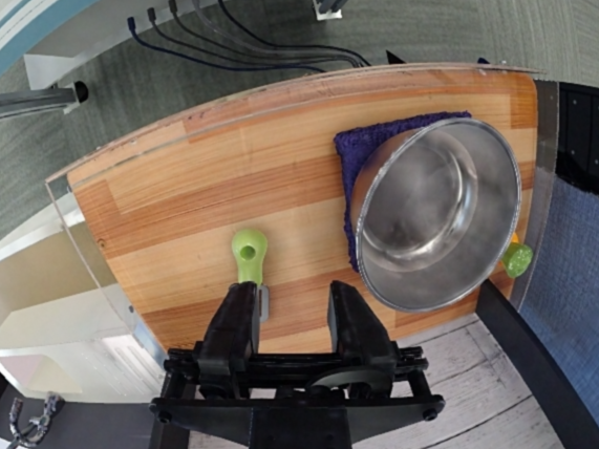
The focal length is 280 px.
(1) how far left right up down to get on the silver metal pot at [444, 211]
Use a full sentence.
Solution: Aiming the tool tip at the silver metal pot without moving forward requires 11.1 centimetres right and 2.3 centimetres up.
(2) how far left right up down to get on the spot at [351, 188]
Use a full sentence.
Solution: Aiming the tool tip at the spot at [351, 188] without moving forward requires 3.6 centimetres right and 3.9 centimetres up.
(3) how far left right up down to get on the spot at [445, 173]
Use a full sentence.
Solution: Aiming the tool tip at the spot at [445, 173] without moving forward requires 10.6 centimetres right and 5.1 centimetres up.
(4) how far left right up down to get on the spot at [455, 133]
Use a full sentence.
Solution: Aiming the tool tip at the spot at [455, 133] without moving forward requires 9.7 centimetres right and 8.1 centimetres up.
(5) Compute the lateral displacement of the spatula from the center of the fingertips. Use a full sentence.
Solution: The horizontal offset in the image from the tool tip to the spatula is 2.9 centimetres left.
